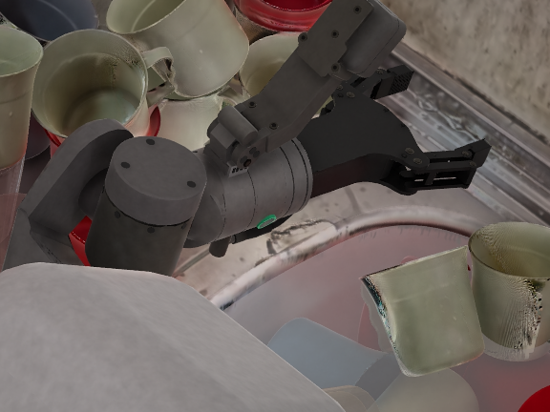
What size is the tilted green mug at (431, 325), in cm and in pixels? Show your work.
True span: about 8.4 cm
Endpoints: (412, 260), (445, 369)
Apparent span = sqrt((445 - 412)^2 + (369 - 260)^2) = 114 px
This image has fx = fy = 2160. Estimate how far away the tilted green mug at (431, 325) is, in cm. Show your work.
Depth = focal length * true span / apparent span = 2160 * 8.4 / 114 = 159.2 cm
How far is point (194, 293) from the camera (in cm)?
85.4
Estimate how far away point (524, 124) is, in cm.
169.4
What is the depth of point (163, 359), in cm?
75.9
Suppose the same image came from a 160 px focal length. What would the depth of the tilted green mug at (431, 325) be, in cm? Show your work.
Depth = focal length * true span / apparent span = 160 * 8.4 / 114 = 11.8 cm
